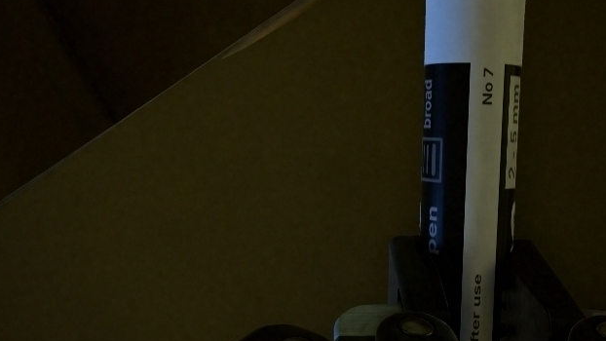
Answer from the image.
between pixel 27,321 and pixel 591,7 which is further from camera -> pixel 27,321
is the camera less than 4 inches away from pixel 432,216
(Y/N) -> N
depth from camera for pixel 360,274 -> around 7.9 inches
How far does pixel 579,13 lie from the point of view of this shot? -> around 7.9 inches
What distance is pixel 364,95 from the camera at? -> around 8.4 inches
Is pixel 117,327 at less than 4 inches from the camera? (Y/N) -> N
